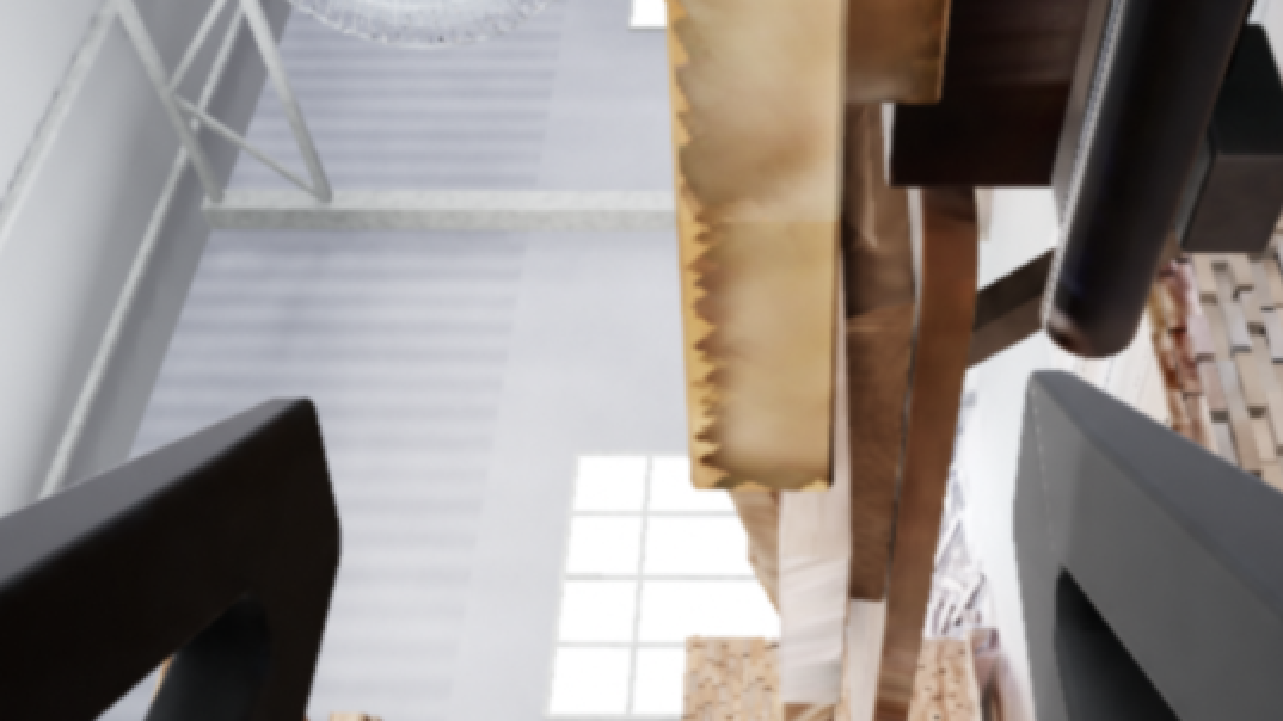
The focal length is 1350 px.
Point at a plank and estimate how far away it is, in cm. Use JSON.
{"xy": [756, 251], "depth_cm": 18.1}
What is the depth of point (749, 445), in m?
0.201
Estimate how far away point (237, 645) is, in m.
0.088
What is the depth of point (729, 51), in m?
0.165
